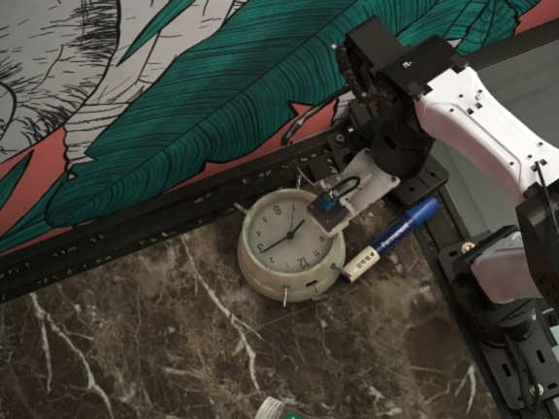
Depth of the spot at (418, 333) from the viewer? Report lengths in feet. Round it. Just the number.
7
What is the distance between the camera and the spot at (452, 308)? Report lengths in feet. Round it. Just the number.
7
Say which is nearer to the lens: the spot at (554, 329) or the spot at (452, 84).
spot at (452, 84)
Of the two, the spot at (434, 391) and the spot at (543, 174), which is closest to the camera?
spot at (543, 174)
Tell me how far into the scene the spot at (504, 261) sits, measured from the camera. Report lengths in feet. Round it. Just the number.
6
